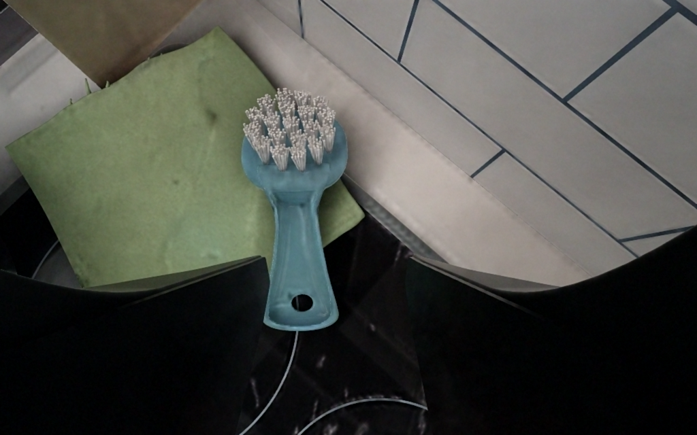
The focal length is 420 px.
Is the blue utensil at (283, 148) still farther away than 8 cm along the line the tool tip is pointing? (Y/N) N
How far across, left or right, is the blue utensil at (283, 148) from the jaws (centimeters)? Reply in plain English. I need to move sideways to line up with the blue utensil at (283, 148), and the move is 1.9 cm to the left.
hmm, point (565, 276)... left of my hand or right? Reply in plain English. With respect to the fingers, point (565, 276) is located on the right.
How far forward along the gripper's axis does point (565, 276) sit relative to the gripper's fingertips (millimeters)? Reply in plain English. Projected onto the approach axis, the distance from the fingertips to point (565, 276) comes to 34 mm.
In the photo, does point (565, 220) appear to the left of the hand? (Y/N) N
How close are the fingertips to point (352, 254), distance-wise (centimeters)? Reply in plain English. Distance from the claw tips to point (352, 254) is estimated at 4.9 cm.
